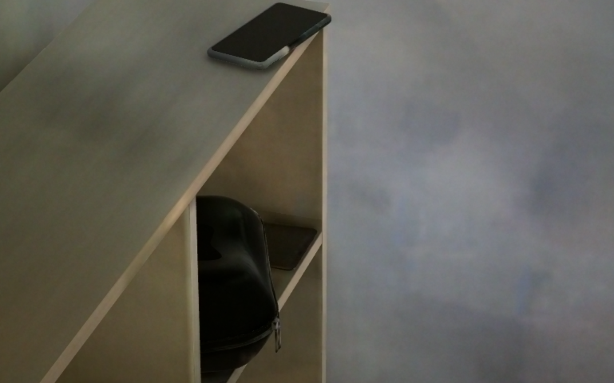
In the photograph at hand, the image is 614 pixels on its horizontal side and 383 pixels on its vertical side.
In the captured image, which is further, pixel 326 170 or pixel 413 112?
pixel 413 112

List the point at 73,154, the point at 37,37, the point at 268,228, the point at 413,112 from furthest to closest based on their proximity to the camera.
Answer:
the point at 413,112
the point at 268,228
the point at 37,37
the point at 73,154

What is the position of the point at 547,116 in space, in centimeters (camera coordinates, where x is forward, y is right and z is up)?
(260.0, 30.6, 9.5)

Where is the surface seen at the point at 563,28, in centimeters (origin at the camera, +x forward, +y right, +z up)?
(253.5, 31.8, 20.3)

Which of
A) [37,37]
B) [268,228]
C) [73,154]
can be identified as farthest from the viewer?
[268,228]

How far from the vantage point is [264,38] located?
213.9 cm

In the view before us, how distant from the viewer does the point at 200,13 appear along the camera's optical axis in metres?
2.214

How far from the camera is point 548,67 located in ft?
8.420

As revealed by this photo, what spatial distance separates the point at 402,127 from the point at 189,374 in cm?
76.5

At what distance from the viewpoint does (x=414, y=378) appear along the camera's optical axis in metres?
2.861

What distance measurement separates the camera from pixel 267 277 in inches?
82.92

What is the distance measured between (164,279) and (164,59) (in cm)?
27.6

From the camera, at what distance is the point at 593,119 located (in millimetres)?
2581

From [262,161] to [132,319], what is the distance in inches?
15.71

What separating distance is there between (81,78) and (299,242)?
374 millimetres

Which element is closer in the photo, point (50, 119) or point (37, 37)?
point (50, 119)

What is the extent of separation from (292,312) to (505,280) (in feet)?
1.391

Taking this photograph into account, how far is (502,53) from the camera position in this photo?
8.458ft

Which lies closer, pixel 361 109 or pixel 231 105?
pixel 231 105

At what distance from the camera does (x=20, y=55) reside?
85.27 inches

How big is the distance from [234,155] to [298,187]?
8.2 cm

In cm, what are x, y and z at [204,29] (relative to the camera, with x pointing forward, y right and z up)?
(218.0, -10.9, 17.3)

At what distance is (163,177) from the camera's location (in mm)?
1899
